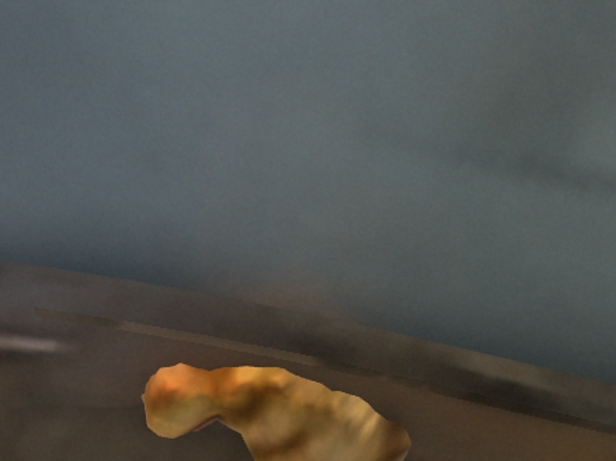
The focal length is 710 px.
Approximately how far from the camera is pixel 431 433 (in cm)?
12.8

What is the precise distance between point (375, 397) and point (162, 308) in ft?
0.131

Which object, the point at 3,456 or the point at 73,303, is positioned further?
the point at 3,456

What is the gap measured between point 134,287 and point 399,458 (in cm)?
5.7

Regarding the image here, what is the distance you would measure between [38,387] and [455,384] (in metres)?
0.077

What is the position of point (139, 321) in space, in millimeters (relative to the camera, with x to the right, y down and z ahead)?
(-28, 15, 118)

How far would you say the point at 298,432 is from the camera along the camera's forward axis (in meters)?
0.124

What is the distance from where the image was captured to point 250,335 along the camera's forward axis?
0.389 feet

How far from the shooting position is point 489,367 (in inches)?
4.68

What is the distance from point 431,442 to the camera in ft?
0.426

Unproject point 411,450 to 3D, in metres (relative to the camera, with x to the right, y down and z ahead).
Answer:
(0.019, 0.041, 0.132)

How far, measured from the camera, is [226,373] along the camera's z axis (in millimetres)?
123

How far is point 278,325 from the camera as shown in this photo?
119mm

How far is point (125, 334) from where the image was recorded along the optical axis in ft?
0.395

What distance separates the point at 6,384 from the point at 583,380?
10.2 cm

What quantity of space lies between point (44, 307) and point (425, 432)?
7.0 cm

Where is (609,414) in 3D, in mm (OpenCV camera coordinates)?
(50, 30, 119)

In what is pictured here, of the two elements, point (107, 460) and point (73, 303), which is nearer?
point (73, 303)

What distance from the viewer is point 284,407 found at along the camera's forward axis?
0.123 metres

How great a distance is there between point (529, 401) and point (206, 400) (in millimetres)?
55
